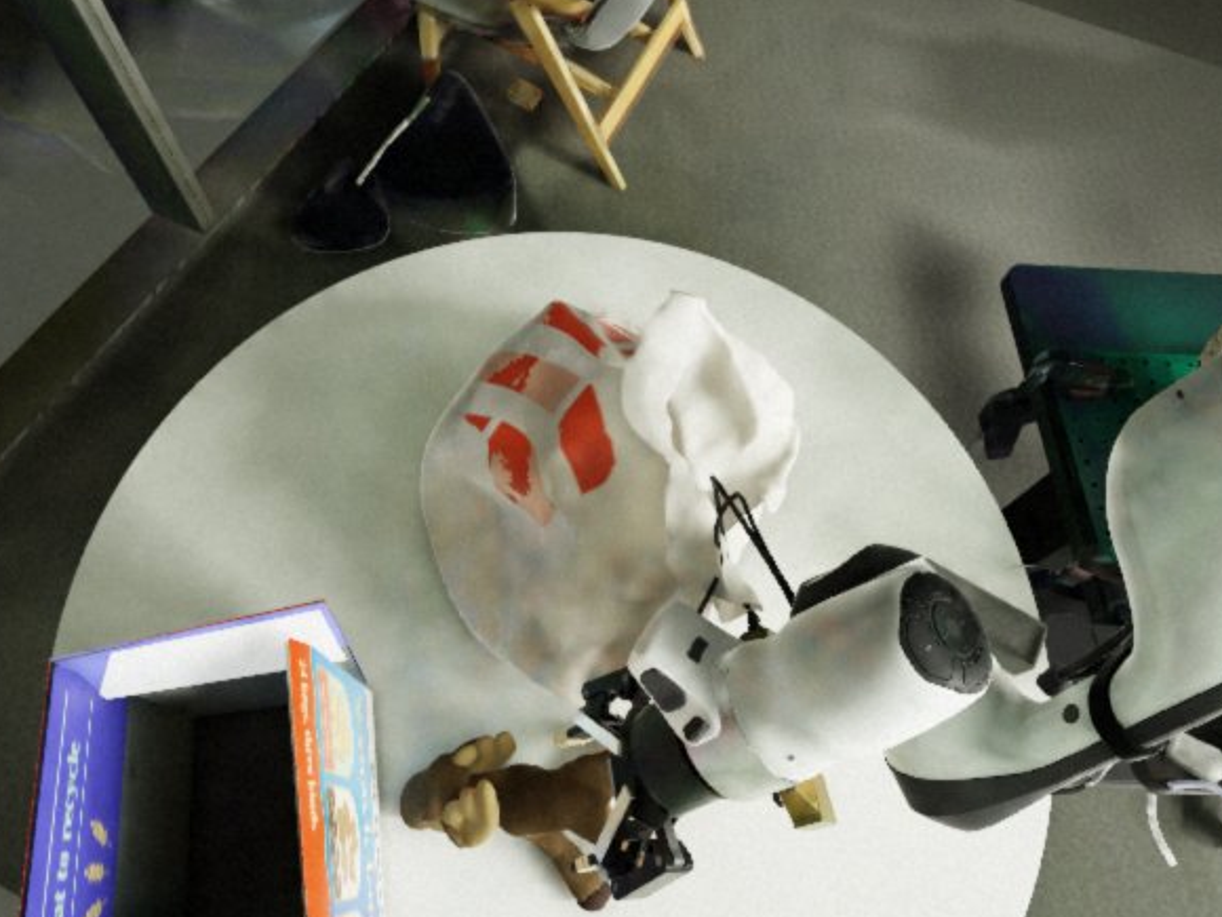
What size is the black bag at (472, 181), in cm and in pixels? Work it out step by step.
Physical size ≈ 38.8 cm
Edges: (400, 123), (515, 216)
Size in pixels = √((515 − 400)² + (216 − 123)²) = 148 px
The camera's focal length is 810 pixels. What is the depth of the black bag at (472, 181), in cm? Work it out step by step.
Distance from the camera = focal length × physical size / size in pixels = 810 × 38.8 / 148 = 212.4 cm
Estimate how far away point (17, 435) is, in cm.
194.9
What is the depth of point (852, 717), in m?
0.441
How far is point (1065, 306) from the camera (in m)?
0.947
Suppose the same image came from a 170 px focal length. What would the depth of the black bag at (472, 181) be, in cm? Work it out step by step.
Distance from the camera = focal length × physical size / size in pixels = 170 × 38.8 / 148 = 44.6 cm
